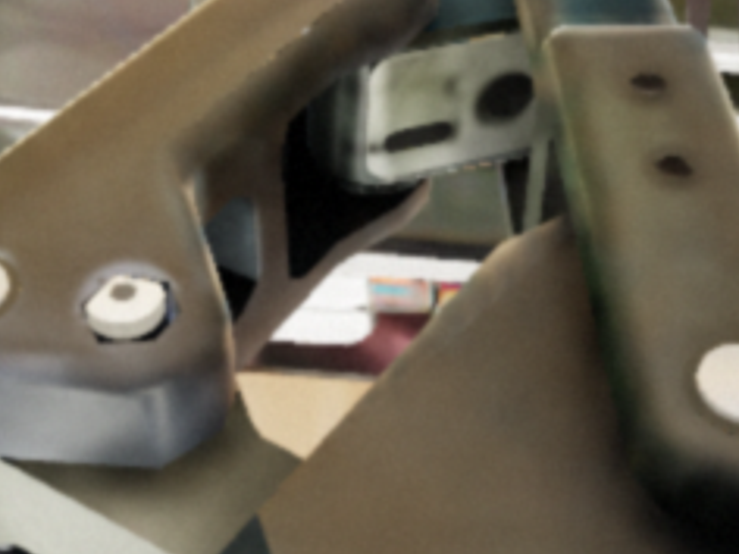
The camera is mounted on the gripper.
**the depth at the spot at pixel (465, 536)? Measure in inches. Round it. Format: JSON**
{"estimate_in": 3}

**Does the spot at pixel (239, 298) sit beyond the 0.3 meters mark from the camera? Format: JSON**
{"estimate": false}

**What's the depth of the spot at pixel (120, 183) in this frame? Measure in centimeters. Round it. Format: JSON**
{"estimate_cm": 9}

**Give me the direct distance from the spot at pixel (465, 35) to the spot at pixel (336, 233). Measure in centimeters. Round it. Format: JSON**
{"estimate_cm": 2}

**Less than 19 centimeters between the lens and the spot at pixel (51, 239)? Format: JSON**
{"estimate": true}

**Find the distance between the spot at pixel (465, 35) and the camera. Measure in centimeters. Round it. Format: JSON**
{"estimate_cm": 12}

